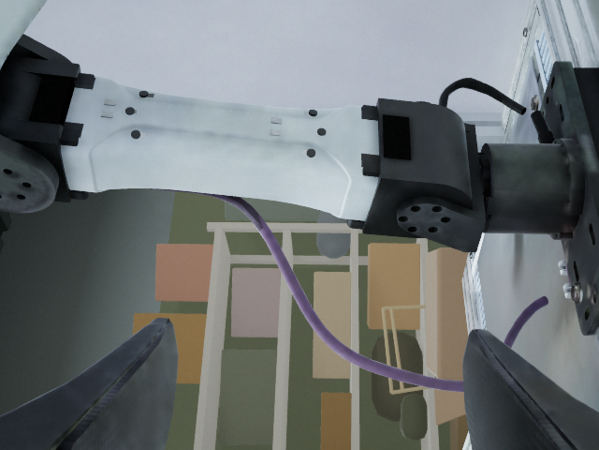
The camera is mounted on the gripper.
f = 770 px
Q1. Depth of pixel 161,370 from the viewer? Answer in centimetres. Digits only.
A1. 13.5

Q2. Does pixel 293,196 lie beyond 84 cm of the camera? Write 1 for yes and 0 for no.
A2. 0

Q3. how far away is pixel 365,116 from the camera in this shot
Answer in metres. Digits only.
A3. 0.498

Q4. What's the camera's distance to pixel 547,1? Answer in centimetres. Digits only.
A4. 69.4

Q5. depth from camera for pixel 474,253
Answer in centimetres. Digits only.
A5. 106.0

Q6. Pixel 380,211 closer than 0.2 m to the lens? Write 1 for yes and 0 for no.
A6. 0

